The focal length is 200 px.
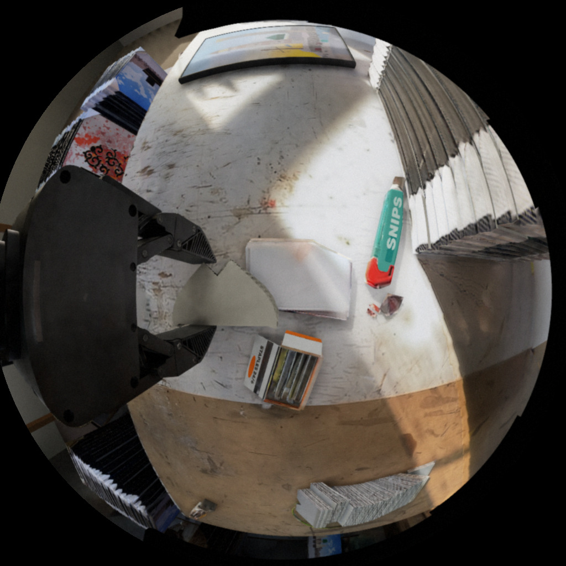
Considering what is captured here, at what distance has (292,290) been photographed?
20.3 centimetres

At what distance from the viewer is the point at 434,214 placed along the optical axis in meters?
0.154

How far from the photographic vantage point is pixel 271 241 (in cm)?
20.9

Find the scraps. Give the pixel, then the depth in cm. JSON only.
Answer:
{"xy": [386, 308], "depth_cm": 20.4}

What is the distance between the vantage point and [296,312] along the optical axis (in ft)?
0.672

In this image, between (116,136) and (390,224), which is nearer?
(390,224)

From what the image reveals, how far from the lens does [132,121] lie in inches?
22.07

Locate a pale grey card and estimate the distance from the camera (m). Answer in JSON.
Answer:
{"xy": [204, 291], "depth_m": 0.174}

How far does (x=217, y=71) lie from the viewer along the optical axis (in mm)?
218

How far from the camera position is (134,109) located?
48.9cm

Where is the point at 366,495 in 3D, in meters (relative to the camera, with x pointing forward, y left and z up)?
(0.178, -0.136, -0.349)

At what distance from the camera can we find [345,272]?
0.653ft

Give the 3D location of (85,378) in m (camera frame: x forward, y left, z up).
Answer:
(0.036, 0.061, -0.029)

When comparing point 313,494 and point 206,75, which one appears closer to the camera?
point 313,494

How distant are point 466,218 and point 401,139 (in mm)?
154

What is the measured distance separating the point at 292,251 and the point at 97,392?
0.190 meters

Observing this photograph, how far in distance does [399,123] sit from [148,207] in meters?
0.293

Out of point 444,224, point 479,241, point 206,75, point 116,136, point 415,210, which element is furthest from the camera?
point 116,136

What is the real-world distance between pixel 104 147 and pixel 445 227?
102.2cm
